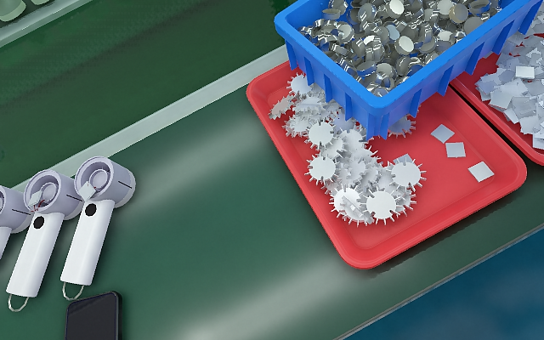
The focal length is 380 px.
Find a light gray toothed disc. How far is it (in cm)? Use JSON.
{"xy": [275, 110], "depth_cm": 55.5}
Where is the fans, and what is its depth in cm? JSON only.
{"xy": [104, 193], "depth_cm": 52.0}
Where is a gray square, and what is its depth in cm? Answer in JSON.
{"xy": [446, 133], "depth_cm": 50.5}
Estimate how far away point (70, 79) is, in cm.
74.7
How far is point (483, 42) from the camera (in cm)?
44.0
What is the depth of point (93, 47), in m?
0.778
